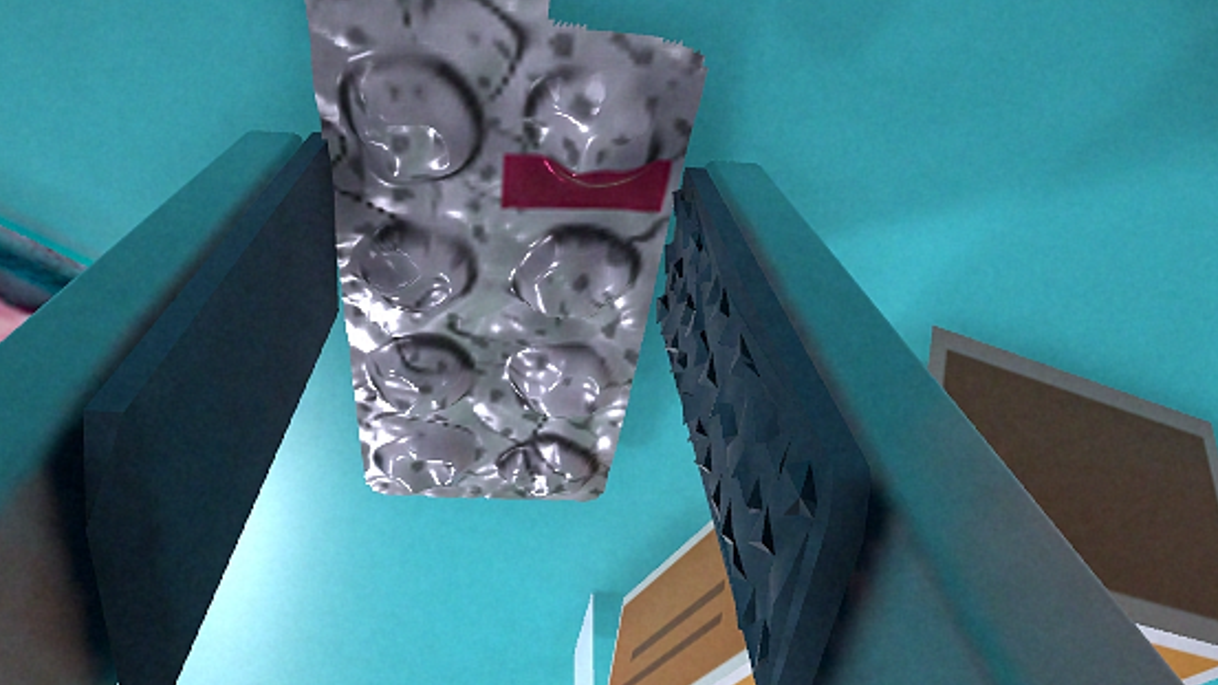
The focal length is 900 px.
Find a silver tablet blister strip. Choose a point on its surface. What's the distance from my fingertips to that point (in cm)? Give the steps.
Where the fingertips would meet: at (499, 236), depth ≈ 9.6 cm
Silver tablet blister strip: at (463, 225), depth ≈ 9.6 cm
Ahead = object depth - fingertip depth = 9.6 - 9.6 = 0.0 cm
Right of the fingertips ≈ -0.4 cm
Down from the fingertips ≈ -0.1 cm
Total distance = √(ahead² + right² + down²) = √(0.0² + (-0.4)² + (-0.1)²) = 0.4 cm
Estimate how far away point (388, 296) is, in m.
0.10
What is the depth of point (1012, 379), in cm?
12.2
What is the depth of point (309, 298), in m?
0.09
